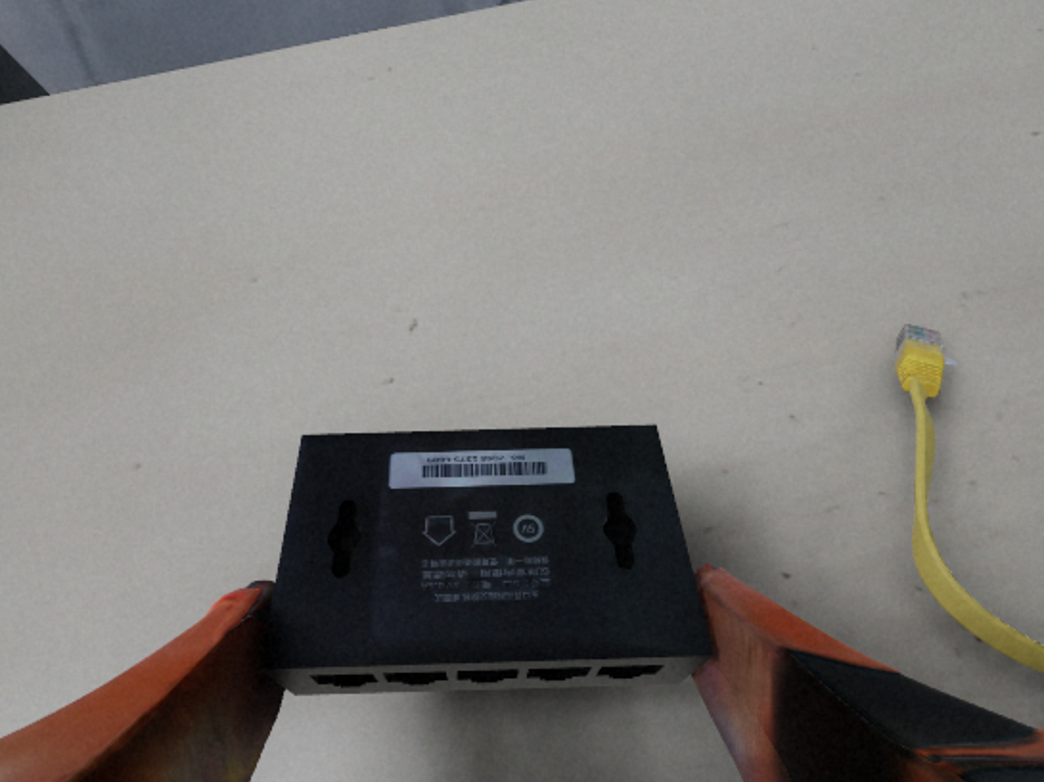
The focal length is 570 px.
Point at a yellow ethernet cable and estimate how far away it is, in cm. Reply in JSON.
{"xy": [918, 344], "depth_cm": 18.2}
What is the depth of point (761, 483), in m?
0.179
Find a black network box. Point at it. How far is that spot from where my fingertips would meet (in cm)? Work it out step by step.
Where the fingertips would meet: pixel (485, 612), depth ≈ 12.2 cm
Black network box: pixel (403, 560), depth ≈ 11.4 cm
Forward = object depth - fingertip depth = 11.4 - 12.2 = -0.8 cm
Right of the fingertips ≈ -1.7 cm
Down from the fingertips ≈ -1.2 cm
Straight-line distance = √(forward² + right² + down²) = √((-0.8)² + (-1.7)² + (-1.2)²) = 2.2 cm
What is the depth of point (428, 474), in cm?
12.6
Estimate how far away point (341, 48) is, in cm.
34.4
